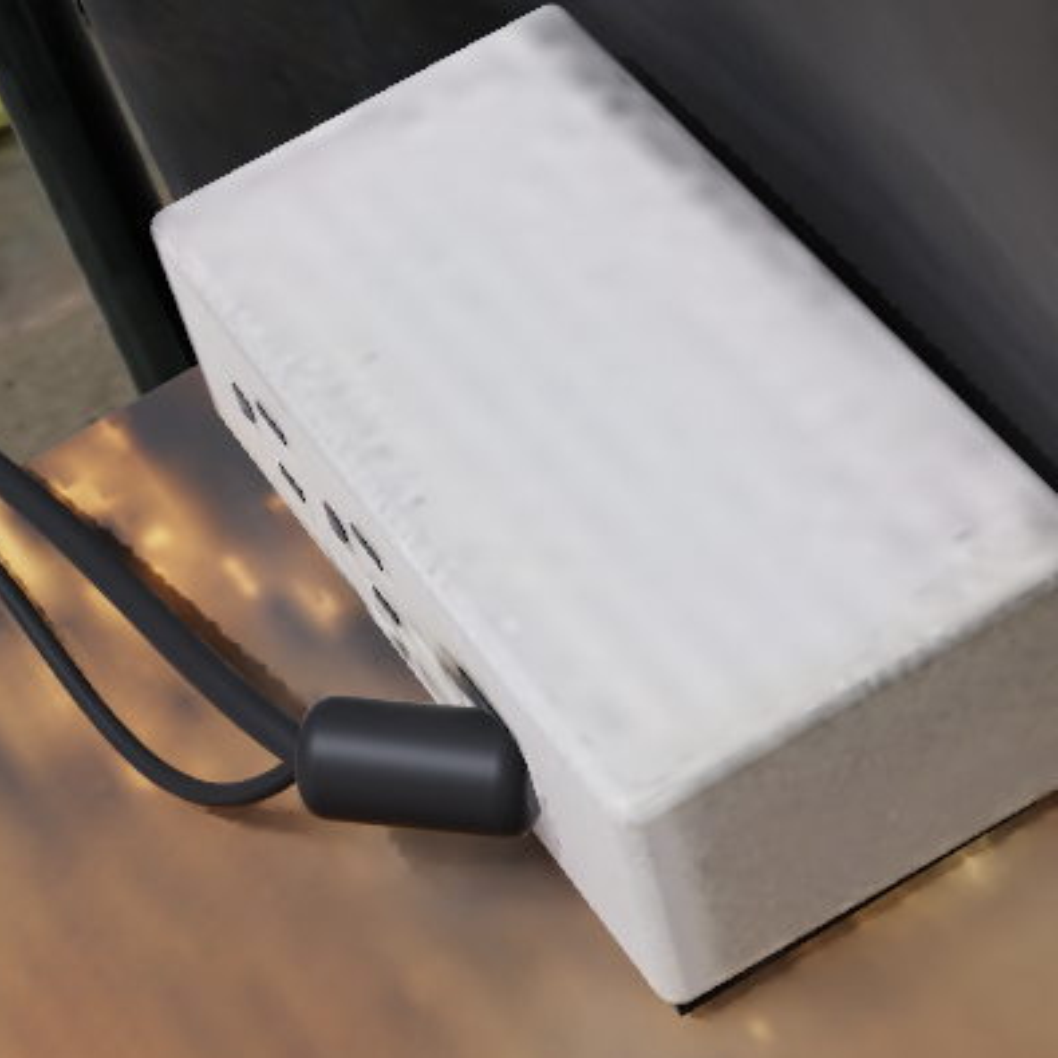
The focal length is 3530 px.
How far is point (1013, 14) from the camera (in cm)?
37.5
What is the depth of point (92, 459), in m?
0.560
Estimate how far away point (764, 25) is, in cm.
48.8
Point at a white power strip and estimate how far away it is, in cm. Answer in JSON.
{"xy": [373, 309], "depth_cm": 49.6}
